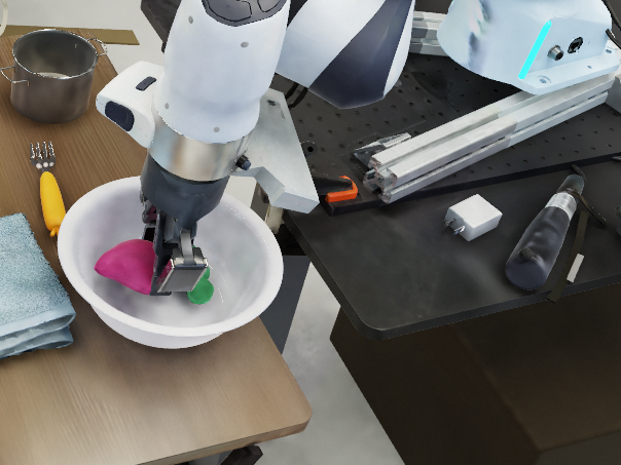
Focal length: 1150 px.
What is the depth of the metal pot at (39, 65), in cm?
136.8
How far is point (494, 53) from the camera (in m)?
1.303
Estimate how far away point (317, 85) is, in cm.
93.2
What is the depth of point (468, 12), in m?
1.311
